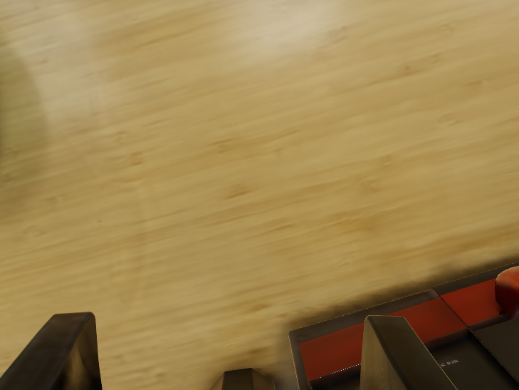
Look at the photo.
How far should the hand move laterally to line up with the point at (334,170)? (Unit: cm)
6.4 cm right

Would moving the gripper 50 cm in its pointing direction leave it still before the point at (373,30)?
nope

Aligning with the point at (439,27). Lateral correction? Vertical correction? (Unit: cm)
12.4 cm right, 9.2 cm up

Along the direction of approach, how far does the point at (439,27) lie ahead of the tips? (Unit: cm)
20.7 cm

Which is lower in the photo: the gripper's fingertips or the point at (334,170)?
the gripper's fingertips

